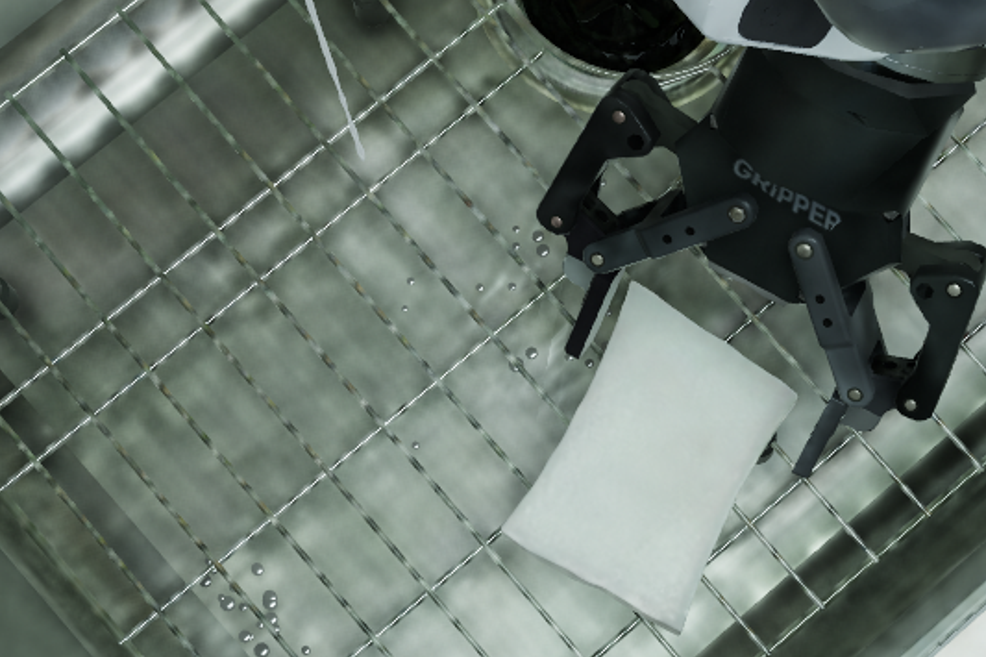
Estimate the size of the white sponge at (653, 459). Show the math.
True size ≈ 10.4 cm
Edge pixels: (588, 585), (718, 338)
Apparent size = sqrt((718 - 588)^2 + (585 - 338)^2) = 279 px
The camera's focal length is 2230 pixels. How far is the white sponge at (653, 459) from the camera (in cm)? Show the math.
Depth = focal length * true size / apparent size = 2230 * 10.4 / 279 = 83.1 cm
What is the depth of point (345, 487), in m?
0.840
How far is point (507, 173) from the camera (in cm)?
89.7
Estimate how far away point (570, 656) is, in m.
0.861
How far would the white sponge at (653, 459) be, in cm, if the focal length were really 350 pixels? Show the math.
Depth = focal length * true size / apparent size = 350 * 10.4 / 279 = 13.0 cm
